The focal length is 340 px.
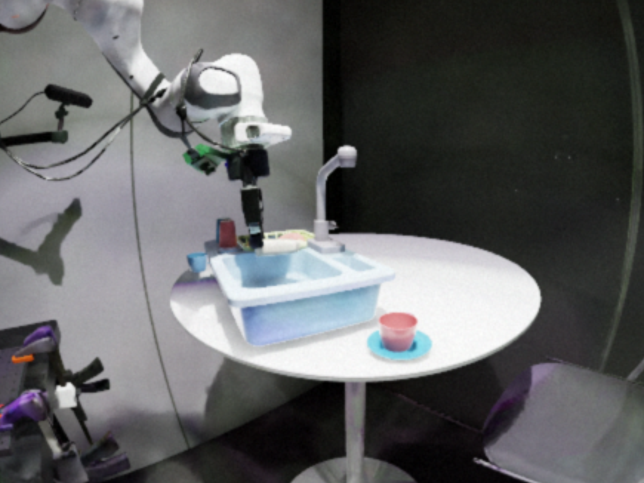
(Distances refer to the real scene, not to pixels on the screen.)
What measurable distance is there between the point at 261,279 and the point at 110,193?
79.3cm

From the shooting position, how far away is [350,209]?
1.856 m

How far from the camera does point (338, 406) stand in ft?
5.812

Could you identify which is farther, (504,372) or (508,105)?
(504,372)

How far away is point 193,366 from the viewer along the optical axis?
1385 mm

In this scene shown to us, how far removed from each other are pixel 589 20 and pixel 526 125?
0.520 m

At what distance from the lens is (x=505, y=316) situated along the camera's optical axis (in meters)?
0.544

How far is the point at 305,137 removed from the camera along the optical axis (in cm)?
163.7

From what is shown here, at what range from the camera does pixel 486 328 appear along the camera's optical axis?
0.511 meters

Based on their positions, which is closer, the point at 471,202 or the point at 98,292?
the point at 98,292

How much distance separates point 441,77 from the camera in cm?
129.9

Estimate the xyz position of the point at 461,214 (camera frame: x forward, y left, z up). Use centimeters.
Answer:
(137.0, -60.1, 11.6)

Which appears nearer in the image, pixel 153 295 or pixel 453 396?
pixel 153 295

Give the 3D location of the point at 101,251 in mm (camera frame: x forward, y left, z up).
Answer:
(1060, 812, -42)

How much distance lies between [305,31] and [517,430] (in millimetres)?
1845

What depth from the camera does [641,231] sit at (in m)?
0.808

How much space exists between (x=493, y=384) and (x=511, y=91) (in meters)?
1.304
